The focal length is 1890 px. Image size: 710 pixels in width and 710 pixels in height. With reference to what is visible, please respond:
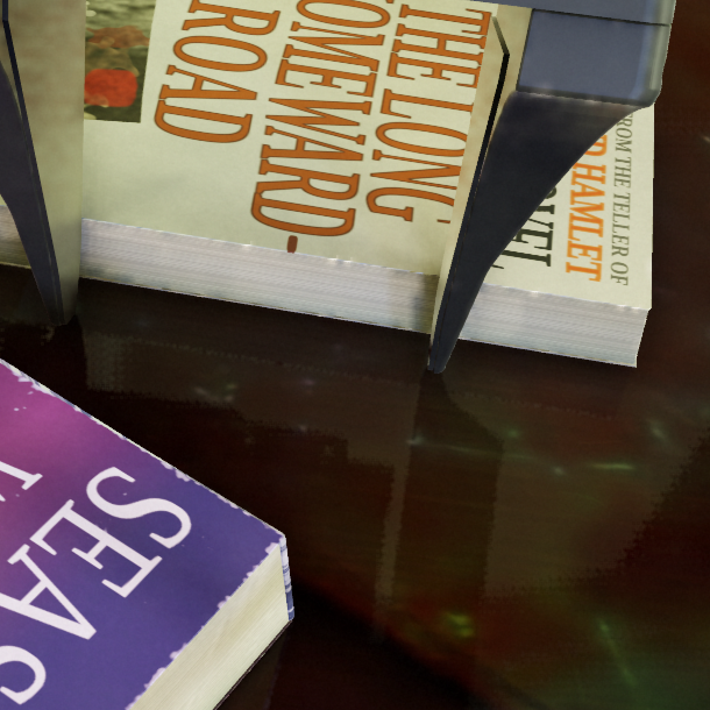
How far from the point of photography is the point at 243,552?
31.2cm

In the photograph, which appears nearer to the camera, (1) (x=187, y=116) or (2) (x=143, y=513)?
(2) (x=143, y=513)

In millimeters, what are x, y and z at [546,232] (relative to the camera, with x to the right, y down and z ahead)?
(40, -25, 392)

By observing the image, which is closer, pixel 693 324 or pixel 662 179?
pixel 693 324

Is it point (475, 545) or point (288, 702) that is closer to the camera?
point (288, 702)

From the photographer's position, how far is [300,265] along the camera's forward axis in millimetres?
384

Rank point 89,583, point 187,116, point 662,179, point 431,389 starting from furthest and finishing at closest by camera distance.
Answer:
point 662,179 → point 187,116 → point 431,389 → point 89,583

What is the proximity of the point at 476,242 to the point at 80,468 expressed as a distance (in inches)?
3.16

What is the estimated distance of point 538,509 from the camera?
36.3 cm

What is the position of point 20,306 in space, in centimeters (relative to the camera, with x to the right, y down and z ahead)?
(-6.8, -1.0, 38.6)

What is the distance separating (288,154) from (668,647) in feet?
0.43

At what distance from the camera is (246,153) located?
40.0 centimetres

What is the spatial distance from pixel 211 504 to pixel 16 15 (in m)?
0.09

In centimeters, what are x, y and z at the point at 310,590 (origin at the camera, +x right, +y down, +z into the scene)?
(-0.8, 4.3, 34.4)

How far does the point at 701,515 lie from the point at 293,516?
3.12 inches

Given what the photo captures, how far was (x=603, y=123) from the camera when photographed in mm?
295

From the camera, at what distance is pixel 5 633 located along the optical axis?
29.7 centimetres

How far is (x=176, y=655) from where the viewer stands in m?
0.30

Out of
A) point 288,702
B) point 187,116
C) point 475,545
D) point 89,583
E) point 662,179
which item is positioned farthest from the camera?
point 662,179

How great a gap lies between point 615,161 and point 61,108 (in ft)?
0.41

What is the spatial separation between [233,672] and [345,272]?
0.309 feet

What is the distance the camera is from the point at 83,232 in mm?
385

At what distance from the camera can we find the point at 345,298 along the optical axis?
38.8cm
